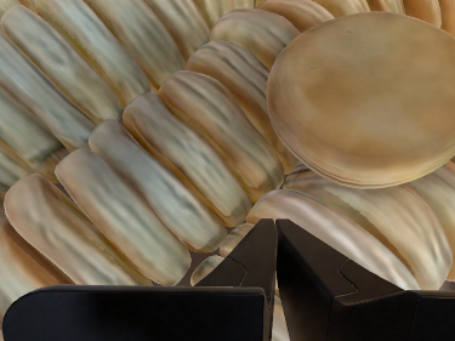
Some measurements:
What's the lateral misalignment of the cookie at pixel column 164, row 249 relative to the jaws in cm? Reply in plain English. To be in line with the cookie at pixel column 164, row 249, the fingertips should slide 4.8 cm left.
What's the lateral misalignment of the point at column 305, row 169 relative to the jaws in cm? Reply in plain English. To be in line with the point at column 305, row 169, the fingertips should slide 2.3 cm right.
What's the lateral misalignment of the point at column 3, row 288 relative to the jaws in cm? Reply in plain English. To be in line with the point at column 3, row 288, the fingertips should slide 11.2 cm left.
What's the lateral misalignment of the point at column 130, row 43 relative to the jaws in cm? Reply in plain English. To be in line with the point at column 130, row 43, the fingertips should slide 8.1 cm left.
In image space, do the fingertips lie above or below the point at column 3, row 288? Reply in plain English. The fingertips appear above the point at column 3, row 288 in the picture.
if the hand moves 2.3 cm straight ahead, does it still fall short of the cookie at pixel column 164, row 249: yes
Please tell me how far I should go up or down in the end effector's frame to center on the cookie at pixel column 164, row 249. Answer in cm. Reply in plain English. In the wrist view, the vertical jog that puts the tool tip in line with the cookie at pixel column 164, row 249 is 3.6 cm down.
